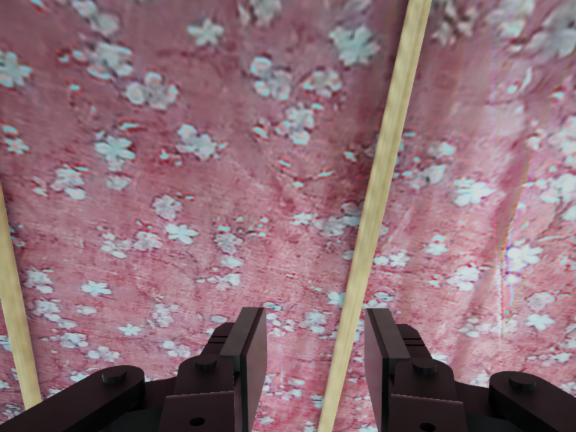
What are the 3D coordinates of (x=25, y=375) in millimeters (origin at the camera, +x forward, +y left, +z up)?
(224, 118, -72)

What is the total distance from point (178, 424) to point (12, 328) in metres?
0.16

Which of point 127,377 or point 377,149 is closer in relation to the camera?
point 127,377

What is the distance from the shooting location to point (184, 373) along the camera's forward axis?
0.11 metres

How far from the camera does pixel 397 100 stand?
13.8 centimetres

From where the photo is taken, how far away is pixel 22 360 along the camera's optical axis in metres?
0.22

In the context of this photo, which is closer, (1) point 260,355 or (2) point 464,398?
(2) point 464,398

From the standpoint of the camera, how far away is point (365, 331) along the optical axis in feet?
0.49

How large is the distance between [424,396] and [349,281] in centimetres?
8.9

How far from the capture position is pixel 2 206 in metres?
0.17

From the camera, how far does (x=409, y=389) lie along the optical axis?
99 mm

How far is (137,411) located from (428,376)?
61mm

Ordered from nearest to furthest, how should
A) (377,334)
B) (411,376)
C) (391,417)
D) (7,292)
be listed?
(391,417) → (411,376) → (377,334) → (7,292)

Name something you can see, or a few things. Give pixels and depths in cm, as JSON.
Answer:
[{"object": "wooden chopstick", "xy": [390, 135], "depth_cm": 14.4}]

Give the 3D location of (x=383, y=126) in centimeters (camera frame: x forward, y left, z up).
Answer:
(14.4, -2.8, 2.6)

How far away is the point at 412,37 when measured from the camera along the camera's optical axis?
127 millimetres

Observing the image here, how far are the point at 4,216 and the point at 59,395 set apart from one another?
0.10 meters

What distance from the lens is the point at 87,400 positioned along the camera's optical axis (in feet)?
0.32
